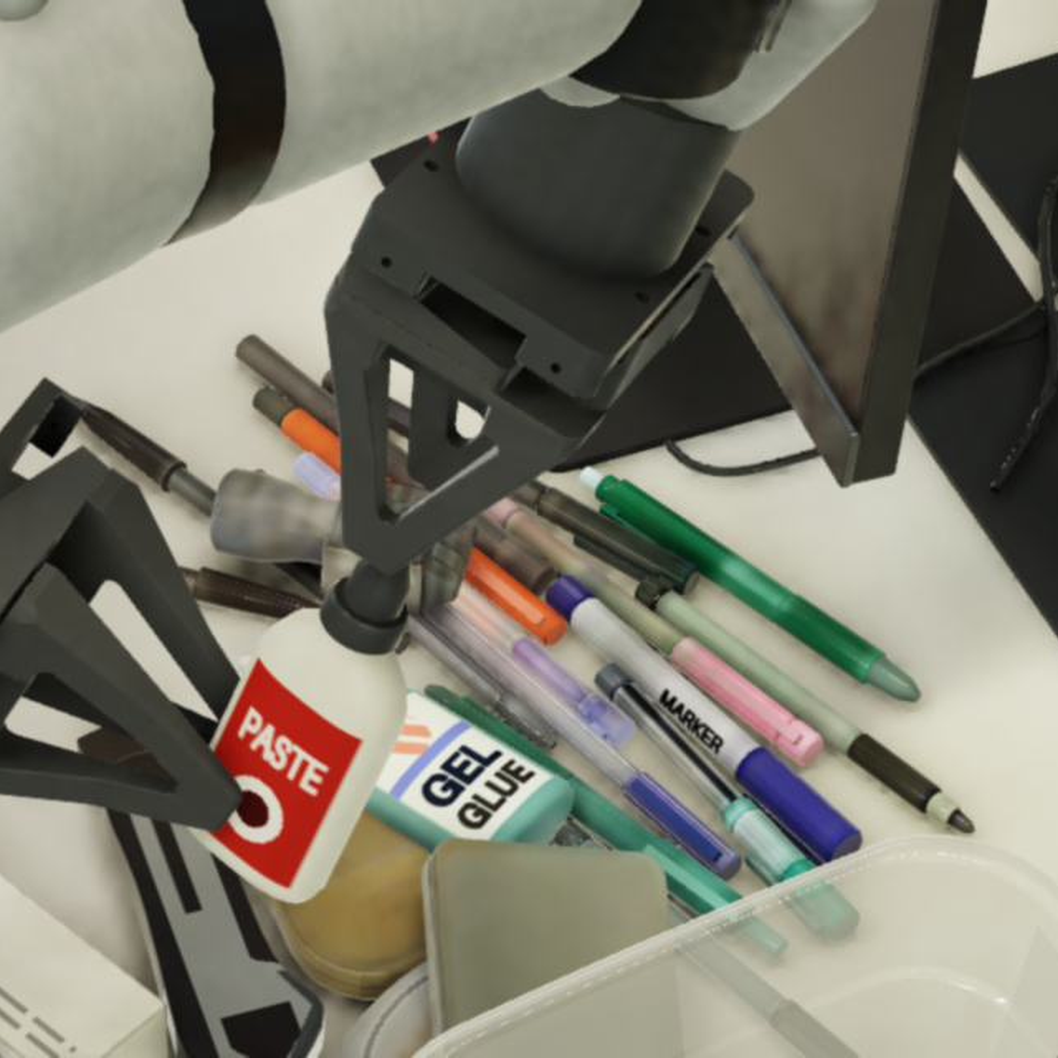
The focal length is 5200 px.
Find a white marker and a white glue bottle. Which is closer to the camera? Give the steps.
White marker: at (627, 647), depth ≈ 154.5 cm
White glue bottle: at (285, 743), depth ≈ 127.2 cm
Compare the depths: 127.2 < 154.5
Answer: white glue bottle
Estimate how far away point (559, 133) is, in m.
1.160
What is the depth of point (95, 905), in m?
1.486
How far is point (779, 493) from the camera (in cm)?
160.5
